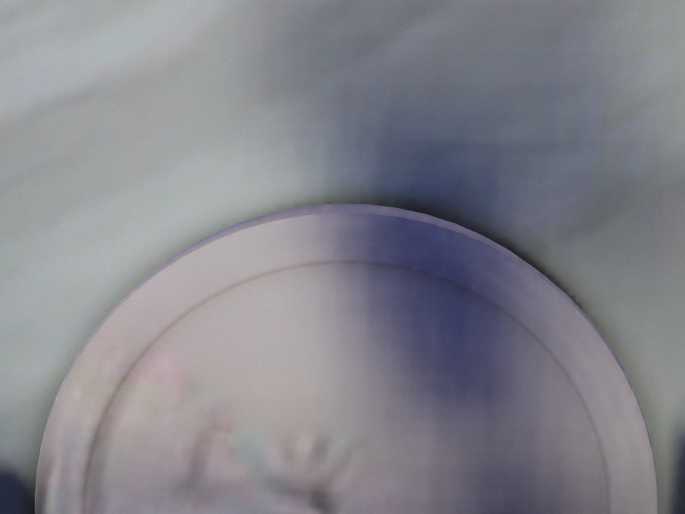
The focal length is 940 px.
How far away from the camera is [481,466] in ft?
0.388

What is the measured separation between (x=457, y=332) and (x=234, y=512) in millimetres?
36

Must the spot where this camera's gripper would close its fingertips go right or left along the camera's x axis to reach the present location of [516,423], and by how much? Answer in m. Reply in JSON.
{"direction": "right", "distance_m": 0.024}

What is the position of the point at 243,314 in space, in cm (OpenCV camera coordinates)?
(-1.2, 0.7, 11.5)

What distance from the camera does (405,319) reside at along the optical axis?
0.115 metres

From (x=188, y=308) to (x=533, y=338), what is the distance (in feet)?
0.139

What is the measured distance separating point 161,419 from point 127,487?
1.0 cm

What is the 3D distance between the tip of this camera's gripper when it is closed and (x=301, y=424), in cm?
1.3

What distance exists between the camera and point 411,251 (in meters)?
0.113

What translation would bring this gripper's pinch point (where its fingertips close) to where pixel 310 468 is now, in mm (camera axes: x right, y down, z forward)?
(-1, -6, 5)

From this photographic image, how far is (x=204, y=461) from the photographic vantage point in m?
0.118

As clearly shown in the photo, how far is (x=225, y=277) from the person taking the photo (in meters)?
0.113

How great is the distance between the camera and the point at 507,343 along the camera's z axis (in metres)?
0.116

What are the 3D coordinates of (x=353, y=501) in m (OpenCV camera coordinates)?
(0.001, 0.031, 0.119)

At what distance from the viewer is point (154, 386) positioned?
116 millimetres

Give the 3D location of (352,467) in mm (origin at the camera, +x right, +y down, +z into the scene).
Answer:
(1, 26, 118)

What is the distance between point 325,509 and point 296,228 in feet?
0.118

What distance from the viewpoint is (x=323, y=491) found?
119 mm

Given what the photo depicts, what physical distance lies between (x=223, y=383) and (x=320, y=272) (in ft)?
0.060

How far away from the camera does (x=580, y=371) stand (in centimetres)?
11.6
